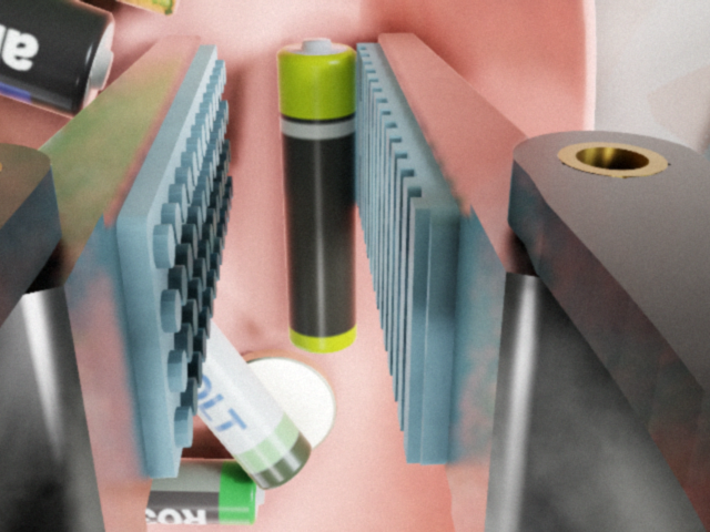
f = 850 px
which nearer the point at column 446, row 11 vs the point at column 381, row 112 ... The point at column 381, row 112.
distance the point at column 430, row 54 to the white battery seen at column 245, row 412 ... 2.3 inches.
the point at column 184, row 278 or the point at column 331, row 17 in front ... The point at column 184, row 278.
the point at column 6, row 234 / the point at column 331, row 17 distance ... 3.2 inches.
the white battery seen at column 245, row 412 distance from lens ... 4.9 inches.
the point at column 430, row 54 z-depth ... 3.9 inches.
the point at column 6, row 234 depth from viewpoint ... 1.5 inches.
